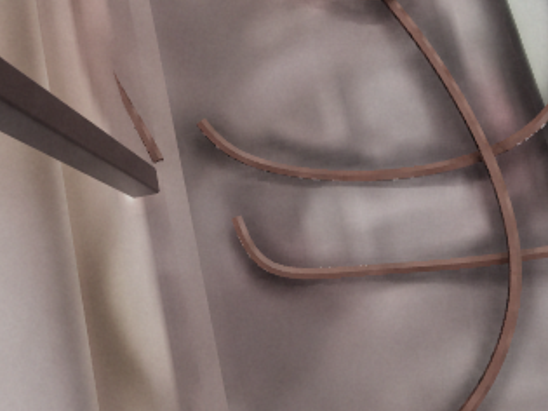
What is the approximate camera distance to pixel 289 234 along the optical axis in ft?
0.985

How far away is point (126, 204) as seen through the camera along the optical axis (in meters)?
0.292

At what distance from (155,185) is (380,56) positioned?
0.336 feet

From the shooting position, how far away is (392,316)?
29.4cm

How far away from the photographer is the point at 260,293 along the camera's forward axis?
0.299 m

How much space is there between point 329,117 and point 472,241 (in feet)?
0.239

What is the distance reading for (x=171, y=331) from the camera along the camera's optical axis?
287mm

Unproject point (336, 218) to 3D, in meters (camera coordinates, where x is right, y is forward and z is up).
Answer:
(0.024, 0.300, -0.004)

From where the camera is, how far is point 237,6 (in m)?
0.313

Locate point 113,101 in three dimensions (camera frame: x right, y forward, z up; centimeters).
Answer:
(-6.1, 29.8, 4.0)

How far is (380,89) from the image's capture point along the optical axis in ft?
0.998

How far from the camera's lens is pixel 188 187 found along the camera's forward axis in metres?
0.305

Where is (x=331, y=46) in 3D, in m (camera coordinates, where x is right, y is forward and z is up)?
(0.023, 0.308, 0.065)

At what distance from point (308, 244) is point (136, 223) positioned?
0.214 feet

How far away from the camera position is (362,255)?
0.976 ft

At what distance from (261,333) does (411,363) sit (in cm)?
5.6
